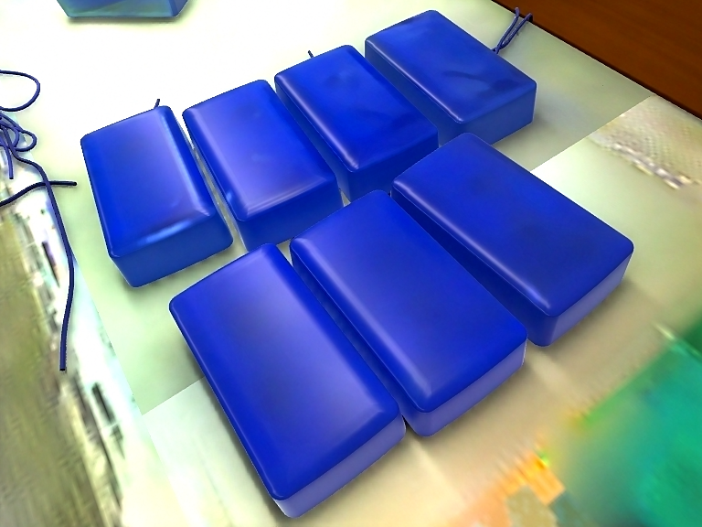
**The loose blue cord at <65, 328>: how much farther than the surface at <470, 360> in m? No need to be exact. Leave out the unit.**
0.07

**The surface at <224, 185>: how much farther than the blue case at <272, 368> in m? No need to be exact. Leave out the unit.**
0.08

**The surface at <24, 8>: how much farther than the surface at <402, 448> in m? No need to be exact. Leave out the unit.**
0.32

